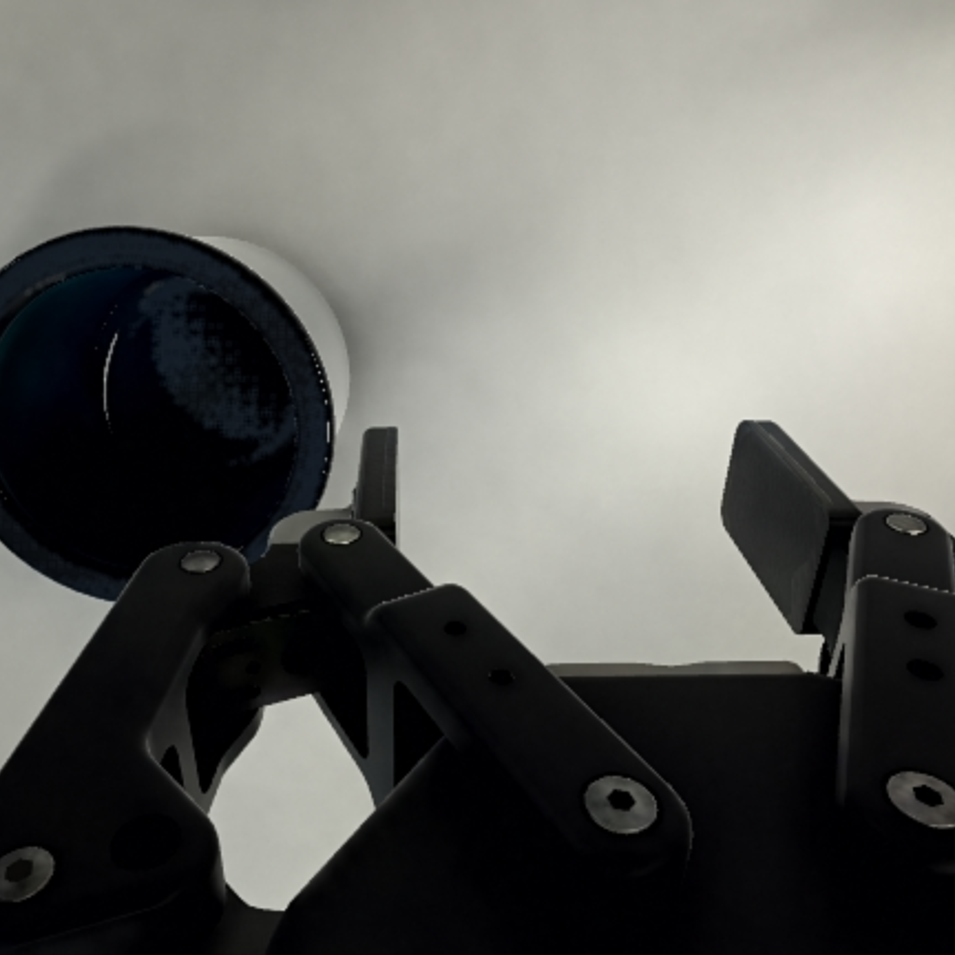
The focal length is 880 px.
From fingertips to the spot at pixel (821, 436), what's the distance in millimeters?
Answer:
195 millimeters
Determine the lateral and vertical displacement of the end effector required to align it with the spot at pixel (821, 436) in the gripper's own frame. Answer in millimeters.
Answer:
right by 124 millimeters, down by 60 millimeters
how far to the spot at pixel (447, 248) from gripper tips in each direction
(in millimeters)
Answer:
left by 13 millimeters, up by 5 millimeters, forward by 155 millimeters
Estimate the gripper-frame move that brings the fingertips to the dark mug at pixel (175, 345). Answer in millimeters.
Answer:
left by 108 millimeters, down by 24 millimeters, forward by 138 millimeters
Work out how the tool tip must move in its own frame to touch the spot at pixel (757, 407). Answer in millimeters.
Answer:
right by 99 millimeters, down by 49 millimeters, forward by 141 millimeters
